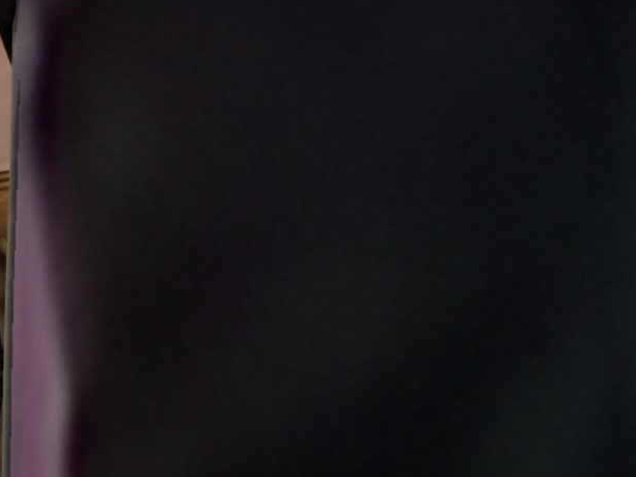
Point (105, 184) appears at a camera distance of 11.1 cm.
Looking through the camera, point (319, 156) is about 11.2 cm away.
Point (33, 164) is at a depth of 11.2 cm.
The direct distance between point (33, 164) and point (319, 156) works out to 2.9 cm.
The range from the camera to point (300, 171) is 11.2 cm.
The distance separating point (490, 404) and point (266, 88) is roughly 3.9 cm.
The distance between the lens and point (266, 88) is 11.4 cm.
The vector from point (300, 171) to point (105, 184) has a length of 1.9 cm.
